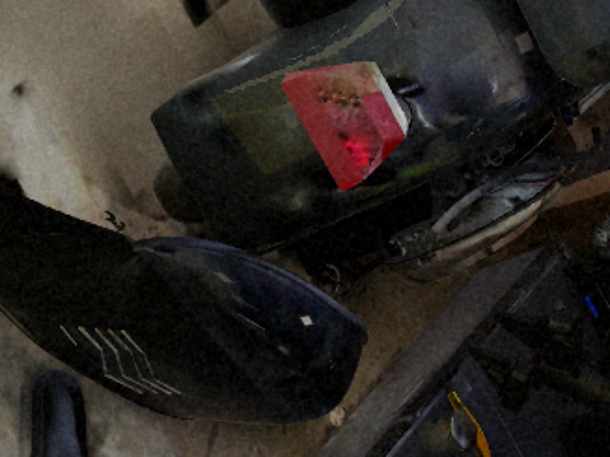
Estimate how far from the lens the black scooter side panel at (288, 344) is. [m]
Answer: approx. 4.19m
Find the depth of the spot at (221, 346). [m]
Answer: approx. 4.18m
between the spot at (597, 435) and the spot at (353, 19) which is further from camera
Answer: the spot at (597, 435)
Find the depth of the spot at (556, 191). [m]
Answer: approx. 4.45m
What's the distance to the spot at (137, 260) from the camera position? [m]
Answer: approx. 4.12m
Less than 10m between the lens and the spot at (99, 360)? True or false?
Answer: true
What is the distance between the camera and the spot at (297, 278)? [m]
Answer: approx. 4.19m
